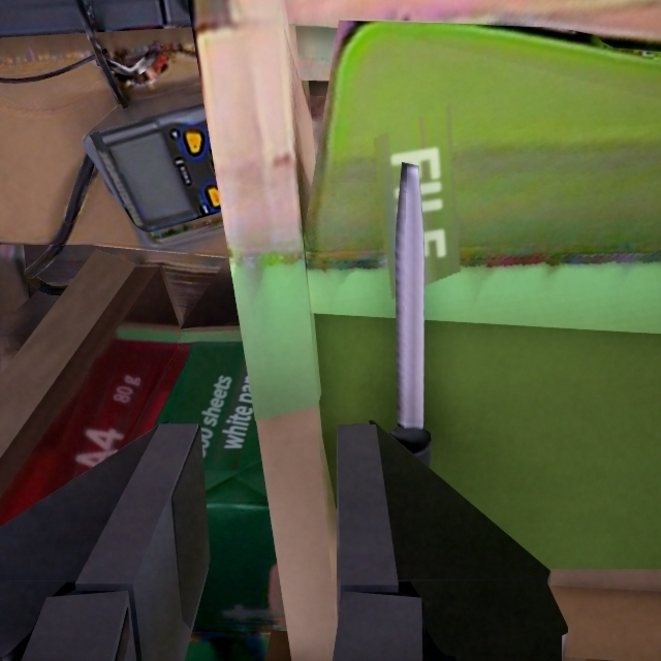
### How much distance lies between the black screwdriver @ (412, 367) and point (313, 82), point to point (inches)? Roughly is fine.
3 inches.

### How much distance lies between point (575, 90) and point (485, 392), point to point (inches)? Roughly is fine.
3 inches.

### How much distance lies between point (457, 124) and point (167, 459), point to point (inches)? Roughly is fine.
3 inches.

### How much distance lies between point (483, 72) and point (214, 18), point to point (inches)? Roughly is fine.
2 inches.

### Does the black screwdriver @ (412, 367) fall at a range of less than 4 inches from the camera?
No.

### From the viewpoint of this shot, is point (214, 18) under 3 inches away?
No.

